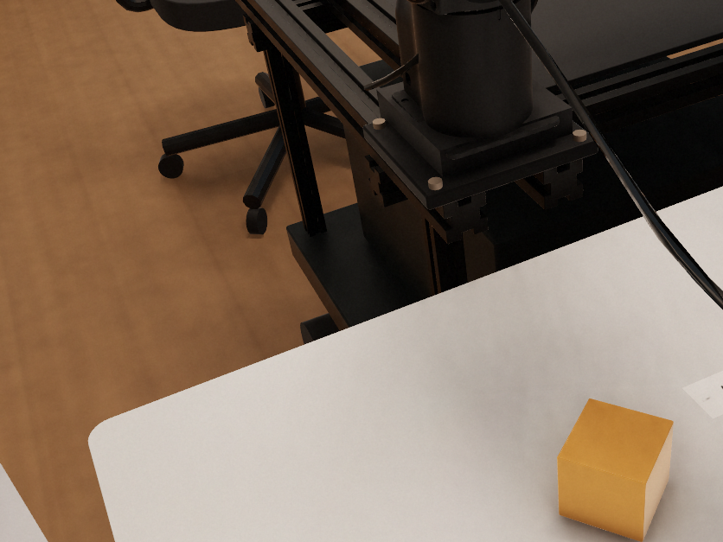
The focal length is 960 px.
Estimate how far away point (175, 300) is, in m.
1.88
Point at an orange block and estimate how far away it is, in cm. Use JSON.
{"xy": [618, 488], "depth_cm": 41.1}
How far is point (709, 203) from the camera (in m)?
0.62
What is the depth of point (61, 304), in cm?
190.3
